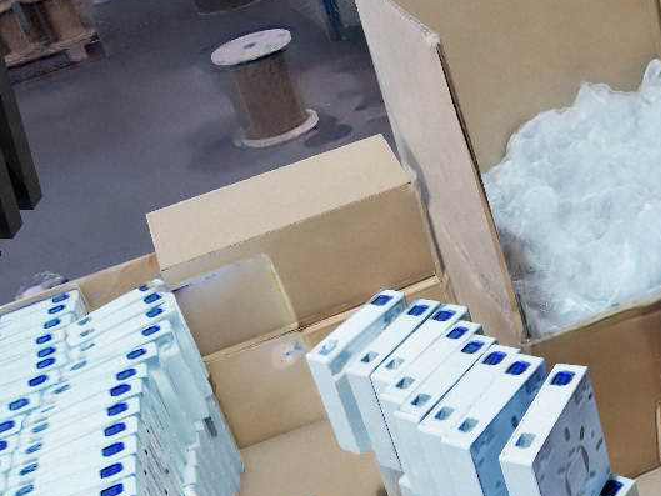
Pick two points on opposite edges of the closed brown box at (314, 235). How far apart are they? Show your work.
Physical span ≈ 21.6 cm
Endpoints: (167, 287), (415, 201)
Apparent span = sqrt((415 - 167)^2 + (287 - 201)^2) = 262 px
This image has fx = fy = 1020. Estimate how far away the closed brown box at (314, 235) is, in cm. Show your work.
Depth = focal length * physical span / apparent span = 1020 * 21.6 / 262 = 84.1 cm
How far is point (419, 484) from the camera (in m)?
0.646
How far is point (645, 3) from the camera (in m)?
0.963
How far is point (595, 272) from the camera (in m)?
0.758
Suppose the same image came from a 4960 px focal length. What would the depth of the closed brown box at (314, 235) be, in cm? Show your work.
Depth = focal length * physical span / apparent span = 4960 * 21.6 / 262 = 408.9 cm
